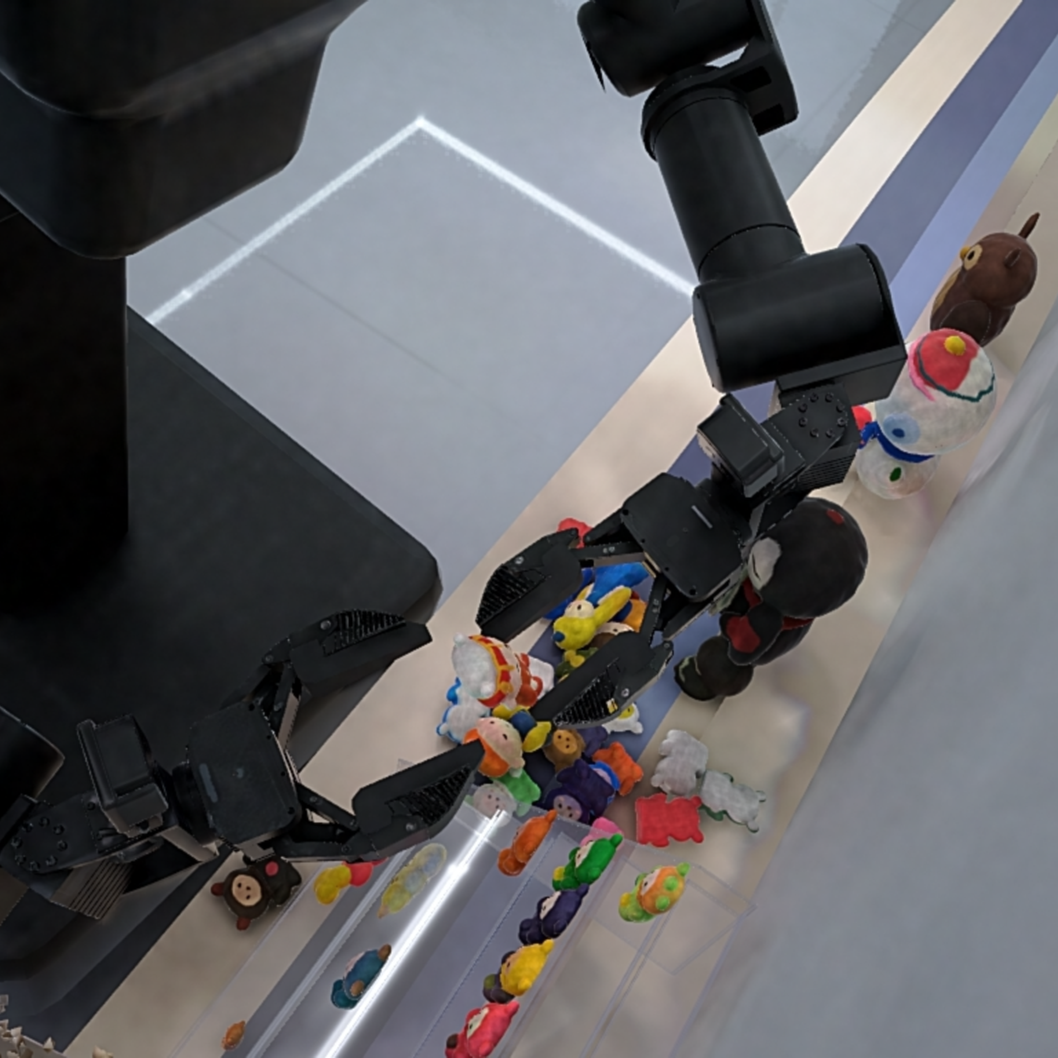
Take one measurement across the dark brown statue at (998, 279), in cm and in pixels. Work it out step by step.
Physical size ≈ 7.7 cm
Endpoints: (961, 260), (1027, 295)
Size in the image = √((1027 - 961)² + (295 - 260)²) = 75 px
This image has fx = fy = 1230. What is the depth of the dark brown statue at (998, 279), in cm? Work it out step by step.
Distance = focal length · physical size / size in the image = 1230 · 7.7 / 75 = 126.3 cm
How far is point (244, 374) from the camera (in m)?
1.683
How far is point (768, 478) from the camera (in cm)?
70.4
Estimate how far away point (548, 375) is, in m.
1.821
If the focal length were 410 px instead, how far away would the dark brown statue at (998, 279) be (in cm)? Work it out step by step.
Distance = focal length · physical size / size in the image = 410 · 7.7 / 75 = 42.1 cm
